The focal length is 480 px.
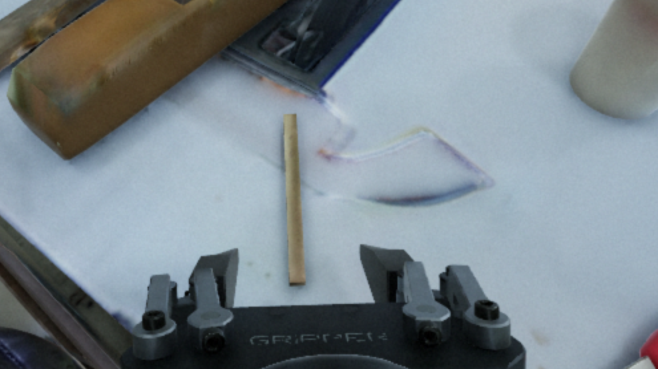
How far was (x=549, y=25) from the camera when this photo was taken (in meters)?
0.374

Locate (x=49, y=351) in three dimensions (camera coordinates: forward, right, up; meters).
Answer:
(0.400, -0.241, -0.143)

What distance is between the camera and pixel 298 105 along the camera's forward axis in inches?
12.72

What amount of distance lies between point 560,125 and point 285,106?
0.178m

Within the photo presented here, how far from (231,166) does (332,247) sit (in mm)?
80

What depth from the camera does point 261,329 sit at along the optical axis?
12.4 centimetres

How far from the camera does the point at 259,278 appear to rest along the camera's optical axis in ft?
0.866

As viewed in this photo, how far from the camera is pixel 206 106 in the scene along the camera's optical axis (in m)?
0.317

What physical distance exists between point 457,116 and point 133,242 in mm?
219

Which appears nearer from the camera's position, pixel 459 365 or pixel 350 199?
pixel 459 365

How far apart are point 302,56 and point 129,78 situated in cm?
13.5

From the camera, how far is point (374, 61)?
0.347 m

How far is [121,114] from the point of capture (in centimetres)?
29.1

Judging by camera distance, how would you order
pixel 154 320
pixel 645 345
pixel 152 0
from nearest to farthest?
pixel 154 320 → pixel 645 345 → pixel 152 0

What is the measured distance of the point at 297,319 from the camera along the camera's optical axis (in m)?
0.130

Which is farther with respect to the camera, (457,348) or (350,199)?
(350,199)

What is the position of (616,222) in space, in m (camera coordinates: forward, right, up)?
(0.297, 0.160, -0.020)
